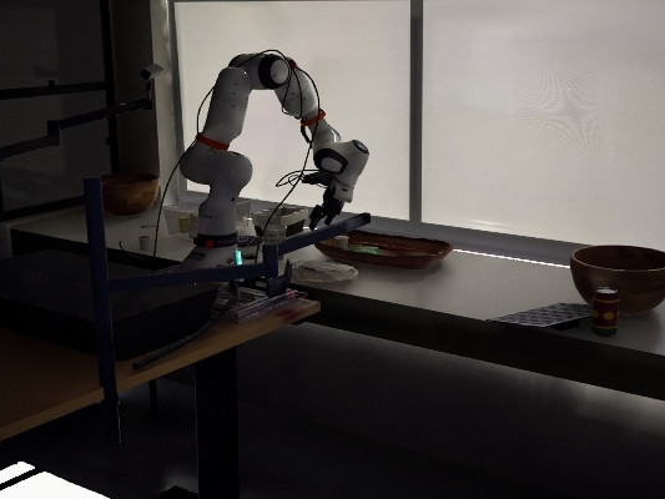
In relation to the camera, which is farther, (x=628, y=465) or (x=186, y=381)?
(x=186, y=381)

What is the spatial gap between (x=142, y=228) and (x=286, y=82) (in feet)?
3.99

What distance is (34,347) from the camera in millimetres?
2419

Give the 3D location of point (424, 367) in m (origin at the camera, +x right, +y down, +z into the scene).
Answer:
(0.349, 0.446, 3.557)

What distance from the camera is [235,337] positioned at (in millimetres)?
2502

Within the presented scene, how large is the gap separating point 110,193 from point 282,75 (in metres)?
1.40

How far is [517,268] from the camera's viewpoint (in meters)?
3.13

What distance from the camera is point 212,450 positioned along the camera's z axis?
298.5 centimetres

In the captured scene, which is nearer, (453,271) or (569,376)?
(569,376)

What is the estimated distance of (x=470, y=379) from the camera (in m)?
3.45

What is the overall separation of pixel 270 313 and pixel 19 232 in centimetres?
156.7

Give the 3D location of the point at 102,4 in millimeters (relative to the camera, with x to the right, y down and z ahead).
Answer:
(-1005, -1074, 4143)

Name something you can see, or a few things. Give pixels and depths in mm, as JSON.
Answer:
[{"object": "red can", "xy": [600, 300], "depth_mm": 2444}, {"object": "large wooden bowl", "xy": [640, 273], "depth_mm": 2539}, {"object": "checkered board", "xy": [558, 314], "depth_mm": 2556}]

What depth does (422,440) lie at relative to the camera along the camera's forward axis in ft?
11.93

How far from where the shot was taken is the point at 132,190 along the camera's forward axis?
12.889 feet

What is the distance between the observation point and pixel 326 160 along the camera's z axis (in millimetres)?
3056

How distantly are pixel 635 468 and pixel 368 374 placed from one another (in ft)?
3.53

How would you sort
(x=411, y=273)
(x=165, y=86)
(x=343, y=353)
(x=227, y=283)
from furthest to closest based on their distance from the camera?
(x=165, y=86) → (x=343, y=353) → (x=411, y=273) → (x=227, y=283)
